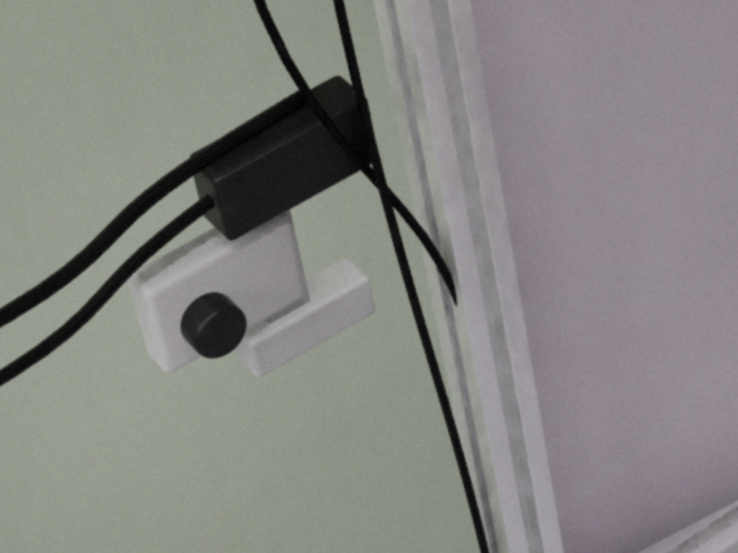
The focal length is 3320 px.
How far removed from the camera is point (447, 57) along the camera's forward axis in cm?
139.2

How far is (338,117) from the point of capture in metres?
1.39

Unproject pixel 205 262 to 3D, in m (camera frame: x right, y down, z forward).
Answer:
(-0.068, -0.006, 1.395)

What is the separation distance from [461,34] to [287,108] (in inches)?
3.09

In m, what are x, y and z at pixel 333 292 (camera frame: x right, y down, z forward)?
(-0.016, 0.007, 1.450)

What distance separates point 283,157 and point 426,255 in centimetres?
12.0

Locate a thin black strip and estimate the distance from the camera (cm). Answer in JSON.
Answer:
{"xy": [447, 418], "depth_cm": 151.1}

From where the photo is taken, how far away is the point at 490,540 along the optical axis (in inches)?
62.98

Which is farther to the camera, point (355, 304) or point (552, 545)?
point (552, 545)

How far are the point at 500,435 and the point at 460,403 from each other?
0.94 inches

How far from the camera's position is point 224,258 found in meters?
1.40

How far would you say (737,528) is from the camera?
1.70 m

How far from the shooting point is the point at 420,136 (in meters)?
1.41

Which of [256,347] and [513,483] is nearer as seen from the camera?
[256,347]

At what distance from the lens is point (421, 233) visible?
143.6 cm

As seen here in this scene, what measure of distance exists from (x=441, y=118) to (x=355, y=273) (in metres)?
0.10

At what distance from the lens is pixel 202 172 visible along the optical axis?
1.37 meters

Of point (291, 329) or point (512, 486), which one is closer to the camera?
point (291, 329)
